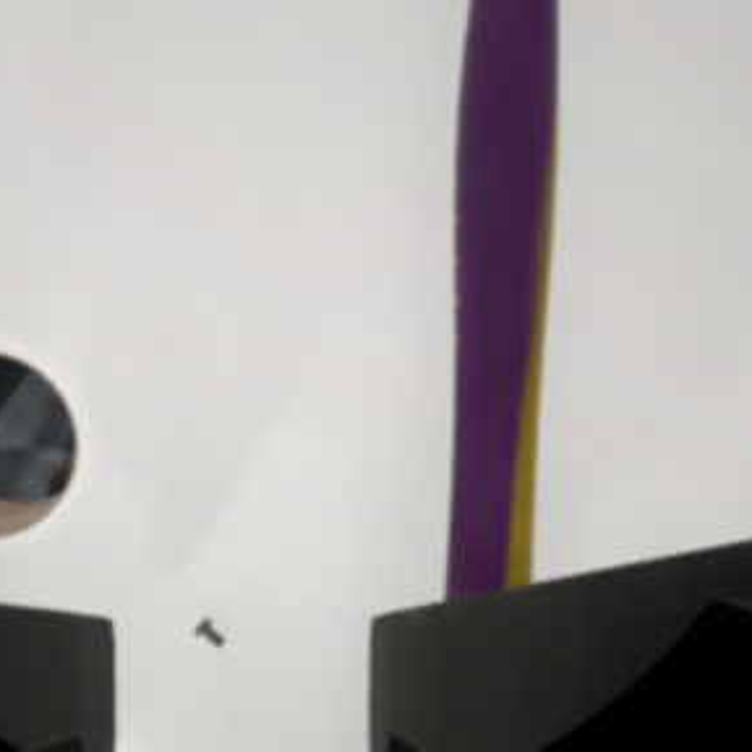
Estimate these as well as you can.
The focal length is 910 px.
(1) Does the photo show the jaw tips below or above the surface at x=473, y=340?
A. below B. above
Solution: A. below
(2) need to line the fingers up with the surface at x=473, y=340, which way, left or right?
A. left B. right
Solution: B. right
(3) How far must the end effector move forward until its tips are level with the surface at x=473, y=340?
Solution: 1.0cm
